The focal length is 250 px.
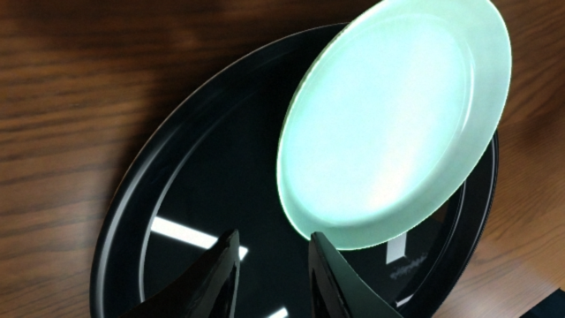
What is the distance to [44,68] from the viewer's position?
11.3cm

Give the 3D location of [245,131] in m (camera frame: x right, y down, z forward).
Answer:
(-0.023, -0.018, 0.155)

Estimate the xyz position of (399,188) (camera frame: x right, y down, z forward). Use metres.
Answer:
(0.105, 0.026, 0.219)

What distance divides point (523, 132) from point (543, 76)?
6.2 cm

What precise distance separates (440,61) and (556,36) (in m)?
0.202

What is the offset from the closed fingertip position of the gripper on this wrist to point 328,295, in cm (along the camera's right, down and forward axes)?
(1.4, 0.1, -3.5)

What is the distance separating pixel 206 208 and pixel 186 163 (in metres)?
0.033

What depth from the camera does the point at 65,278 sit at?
0.145 metres

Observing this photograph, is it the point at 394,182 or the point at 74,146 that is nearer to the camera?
the point at 74,146

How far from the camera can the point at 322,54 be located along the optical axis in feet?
0.383

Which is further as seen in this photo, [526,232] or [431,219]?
[526,232]

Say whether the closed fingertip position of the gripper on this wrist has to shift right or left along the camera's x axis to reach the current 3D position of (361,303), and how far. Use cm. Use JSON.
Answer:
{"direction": "right", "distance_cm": 1.9}

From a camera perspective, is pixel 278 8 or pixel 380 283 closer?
pixel 278 8

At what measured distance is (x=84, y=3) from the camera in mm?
111

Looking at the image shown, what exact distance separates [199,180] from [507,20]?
0.966 ft

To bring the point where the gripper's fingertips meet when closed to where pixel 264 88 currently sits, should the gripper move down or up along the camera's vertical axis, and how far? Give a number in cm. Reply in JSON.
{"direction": "up", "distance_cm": 7.5}

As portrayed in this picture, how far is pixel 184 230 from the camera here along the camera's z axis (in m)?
0.160

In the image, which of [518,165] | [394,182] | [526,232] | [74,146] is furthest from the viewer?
[526,232]

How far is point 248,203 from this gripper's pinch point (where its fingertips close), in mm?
81

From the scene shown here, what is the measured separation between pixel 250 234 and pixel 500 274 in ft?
1.489

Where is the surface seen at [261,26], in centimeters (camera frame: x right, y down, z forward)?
(-1.2, -7.7, 14.2)

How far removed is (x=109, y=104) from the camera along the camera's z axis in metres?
0.126

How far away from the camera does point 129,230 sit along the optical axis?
13.4cm

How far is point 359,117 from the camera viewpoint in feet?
0.548

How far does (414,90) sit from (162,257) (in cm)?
20.6

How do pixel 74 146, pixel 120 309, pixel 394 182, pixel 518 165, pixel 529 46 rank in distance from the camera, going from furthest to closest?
1. pixel 518 165
2. pixel 529 46
3. pixel 394 182
4. pixel 120 309
5. pixel 74 146

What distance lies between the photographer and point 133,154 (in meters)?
0.138
